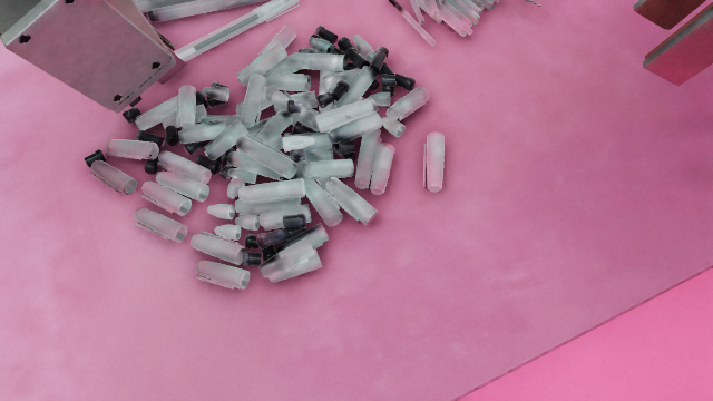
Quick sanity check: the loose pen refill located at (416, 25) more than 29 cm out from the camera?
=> yes
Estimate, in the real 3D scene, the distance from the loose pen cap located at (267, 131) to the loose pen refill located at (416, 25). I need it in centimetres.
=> 13.9 cm
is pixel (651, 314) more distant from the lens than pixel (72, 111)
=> no
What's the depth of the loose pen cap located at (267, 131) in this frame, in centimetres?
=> 42.8 cm
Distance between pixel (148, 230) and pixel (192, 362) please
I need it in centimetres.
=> 8.7 cm
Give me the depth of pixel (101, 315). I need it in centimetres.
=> 39.4 cm
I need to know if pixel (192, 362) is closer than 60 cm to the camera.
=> yes
